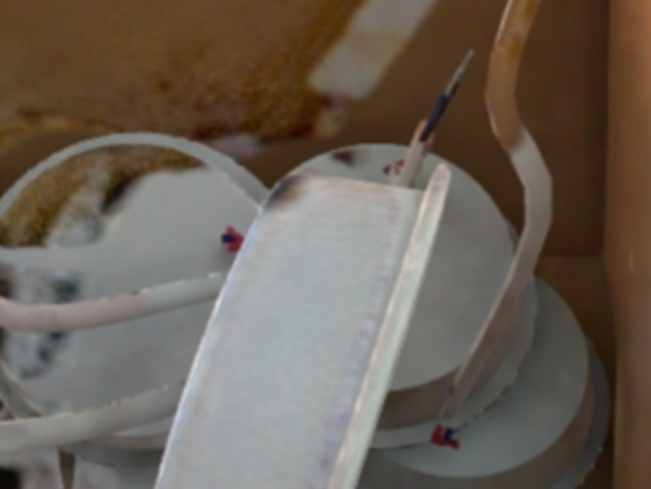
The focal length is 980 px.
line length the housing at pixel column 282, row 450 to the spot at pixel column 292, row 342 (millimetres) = 11
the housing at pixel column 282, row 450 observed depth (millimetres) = 100
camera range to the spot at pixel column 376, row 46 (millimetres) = 235
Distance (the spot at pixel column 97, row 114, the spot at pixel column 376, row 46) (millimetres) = 72
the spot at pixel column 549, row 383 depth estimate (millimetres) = 217
